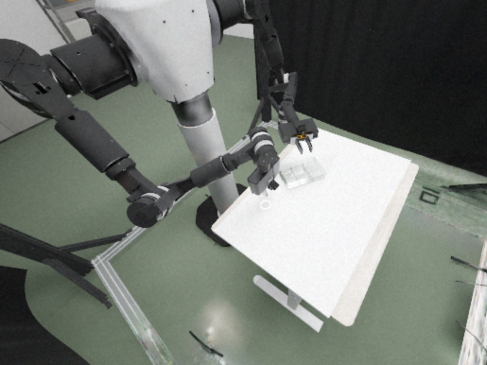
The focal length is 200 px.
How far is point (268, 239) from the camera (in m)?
0.75
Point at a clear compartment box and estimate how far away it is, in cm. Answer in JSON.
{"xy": [303, 170], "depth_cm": 75.9}
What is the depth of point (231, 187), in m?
1.22
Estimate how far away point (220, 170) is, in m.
0.56
